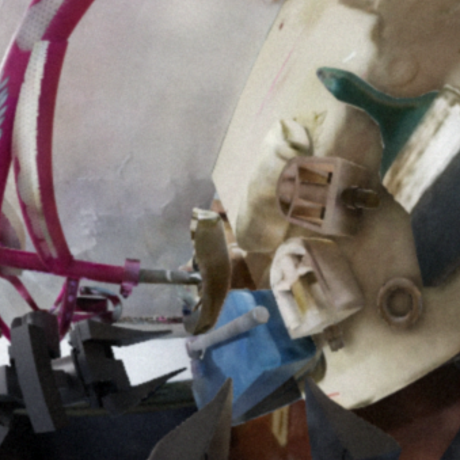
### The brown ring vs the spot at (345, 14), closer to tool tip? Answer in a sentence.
I'd say the brown ring.

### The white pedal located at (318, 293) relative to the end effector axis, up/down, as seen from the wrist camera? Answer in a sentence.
Offset is 5.1 cm up.

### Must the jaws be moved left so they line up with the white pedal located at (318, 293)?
no

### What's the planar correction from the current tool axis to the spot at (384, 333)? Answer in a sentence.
Adjust 8.9 cm to the right and 2.3 cm up.

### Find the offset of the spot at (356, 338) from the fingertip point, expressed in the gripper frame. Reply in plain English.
7.5 cm to the right, 1.3 cm up and 4.8 cm forward to reach the spot at (356, 338).

